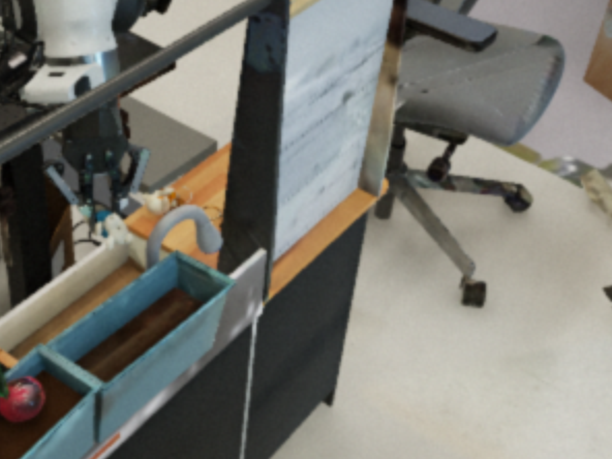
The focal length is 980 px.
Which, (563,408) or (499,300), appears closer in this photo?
(563,408)

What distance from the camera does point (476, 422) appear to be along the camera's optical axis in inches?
84.21

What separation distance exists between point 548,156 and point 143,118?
3.851 feet

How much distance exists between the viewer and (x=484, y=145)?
9.661 ft

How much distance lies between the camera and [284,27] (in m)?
1.225

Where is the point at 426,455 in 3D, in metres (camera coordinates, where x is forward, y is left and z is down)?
(2.057, -0.242, 0.460)

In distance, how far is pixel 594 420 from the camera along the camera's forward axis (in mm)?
2182

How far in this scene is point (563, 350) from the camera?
233.3 centimetres

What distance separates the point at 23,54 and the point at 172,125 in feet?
3.801

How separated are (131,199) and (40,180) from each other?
0.807m

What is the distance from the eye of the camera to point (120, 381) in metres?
1.156

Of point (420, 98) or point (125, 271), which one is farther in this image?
point (420, 98)

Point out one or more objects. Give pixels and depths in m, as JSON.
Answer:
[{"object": "grey faucet spout", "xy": [160, 232], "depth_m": 1.309}, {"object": "teal planter bin", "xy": [156, 335], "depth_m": 1.265}, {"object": "red toy vegetable", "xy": [15, 395], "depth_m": 1.077}]

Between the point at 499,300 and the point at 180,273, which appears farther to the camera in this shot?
the point at 499,300

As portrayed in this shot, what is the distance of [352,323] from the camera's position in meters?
2.324

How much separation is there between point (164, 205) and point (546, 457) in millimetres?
997

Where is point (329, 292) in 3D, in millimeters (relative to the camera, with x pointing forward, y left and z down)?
(1804, -41, 114)

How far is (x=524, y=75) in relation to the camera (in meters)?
2.241
